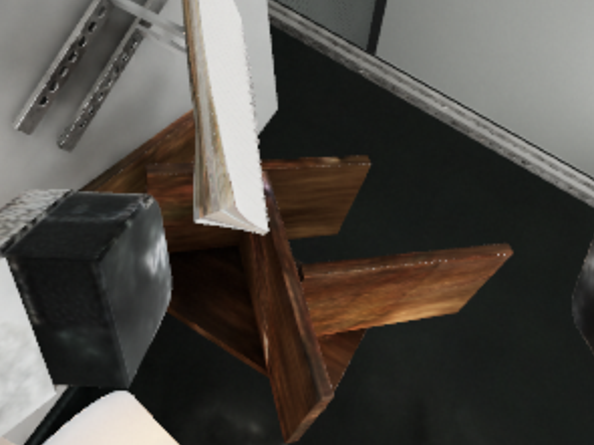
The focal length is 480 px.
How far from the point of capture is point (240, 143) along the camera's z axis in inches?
13.93

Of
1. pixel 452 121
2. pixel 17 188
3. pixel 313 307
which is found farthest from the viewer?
pixel 452 121

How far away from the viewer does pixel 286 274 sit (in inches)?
17.32

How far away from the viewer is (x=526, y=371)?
2.609 feet

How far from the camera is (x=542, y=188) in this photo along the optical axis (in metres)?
0.89

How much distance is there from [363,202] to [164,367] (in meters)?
0.45

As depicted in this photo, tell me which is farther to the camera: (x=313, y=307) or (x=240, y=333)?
(x=240, y=333)

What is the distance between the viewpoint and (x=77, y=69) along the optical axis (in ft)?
1.24

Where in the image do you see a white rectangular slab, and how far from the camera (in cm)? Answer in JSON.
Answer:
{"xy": [216, 147], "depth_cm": 28.0}

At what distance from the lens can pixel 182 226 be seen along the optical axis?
1.823ft

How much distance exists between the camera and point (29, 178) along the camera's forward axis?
0.40 meters

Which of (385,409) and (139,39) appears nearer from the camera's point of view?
(139,39)

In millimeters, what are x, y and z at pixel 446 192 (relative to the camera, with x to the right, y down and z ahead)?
(286, -57, 896)

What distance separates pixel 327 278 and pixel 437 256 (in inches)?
4.96

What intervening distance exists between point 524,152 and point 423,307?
1.088 ft

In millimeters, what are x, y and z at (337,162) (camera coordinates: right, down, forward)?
(47, -68, 545)

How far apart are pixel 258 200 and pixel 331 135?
1.896 feet

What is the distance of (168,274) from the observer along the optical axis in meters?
0.07
